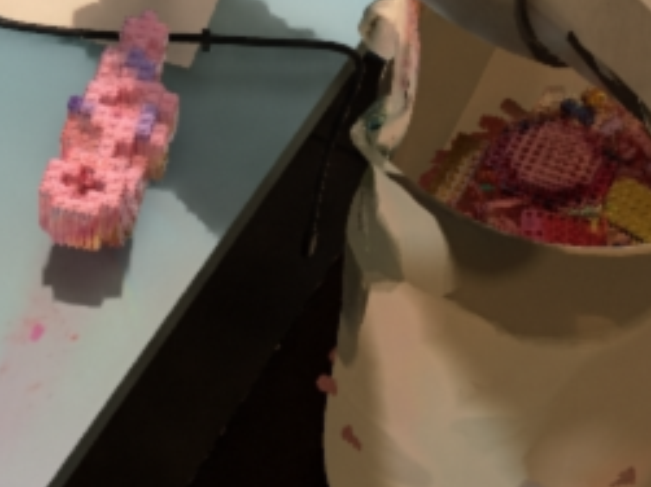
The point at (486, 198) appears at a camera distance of 1.55 m.
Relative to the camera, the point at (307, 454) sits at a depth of 1.48 m.
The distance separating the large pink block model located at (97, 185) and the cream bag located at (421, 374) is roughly 0.22 m.
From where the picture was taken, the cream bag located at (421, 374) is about 1.32 m away.
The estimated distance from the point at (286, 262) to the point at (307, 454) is 0.77 m.
